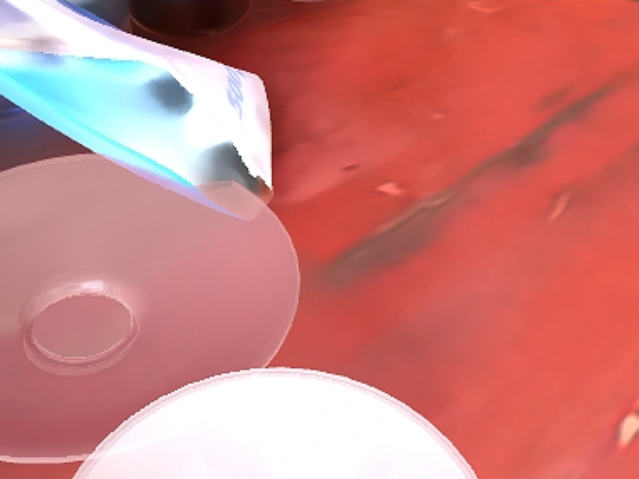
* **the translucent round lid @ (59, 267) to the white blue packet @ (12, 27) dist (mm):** 93
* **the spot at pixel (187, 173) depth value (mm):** 395
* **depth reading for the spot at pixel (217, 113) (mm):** 386
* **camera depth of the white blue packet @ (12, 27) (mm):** 358
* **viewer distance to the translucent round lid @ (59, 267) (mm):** 384
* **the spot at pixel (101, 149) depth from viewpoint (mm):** 401
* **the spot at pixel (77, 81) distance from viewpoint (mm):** 361
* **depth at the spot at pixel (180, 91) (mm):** 373
